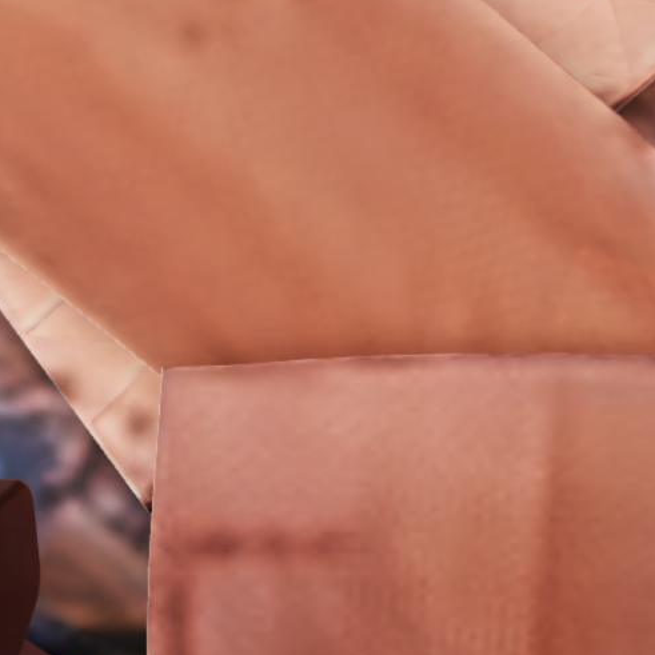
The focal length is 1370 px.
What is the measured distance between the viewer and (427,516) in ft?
0.421

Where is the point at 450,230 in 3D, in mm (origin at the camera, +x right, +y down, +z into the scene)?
(13, -10, 140)

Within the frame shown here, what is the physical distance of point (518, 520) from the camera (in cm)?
12.8

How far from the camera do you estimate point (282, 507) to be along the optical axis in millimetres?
131

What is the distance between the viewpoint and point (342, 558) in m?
0.129

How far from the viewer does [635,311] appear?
0.453 feet

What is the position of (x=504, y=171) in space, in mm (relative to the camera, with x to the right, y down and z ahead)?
(18, -16, 139)

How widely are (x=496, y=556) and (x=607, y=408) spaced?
1.7cm

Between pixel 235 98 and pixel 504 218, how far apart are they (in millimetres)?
30

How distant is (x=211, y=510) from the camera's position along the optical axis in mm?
132

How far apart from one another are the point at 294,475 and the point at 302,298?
0.021 m

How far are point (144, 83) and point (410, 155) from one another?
0.093 feet

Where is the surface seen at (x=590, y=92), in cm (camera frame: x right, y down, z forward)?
(2.7, -2.4, 13.8)

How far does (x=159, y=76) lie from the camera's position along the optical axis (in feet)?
0.469

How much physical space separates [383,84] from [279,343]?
0.029 meters

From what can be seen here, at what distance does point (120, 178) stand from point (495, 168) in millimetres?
39

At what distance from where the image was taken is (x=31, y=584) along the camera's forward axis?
0.373ft

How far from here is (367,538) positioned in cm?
12.9
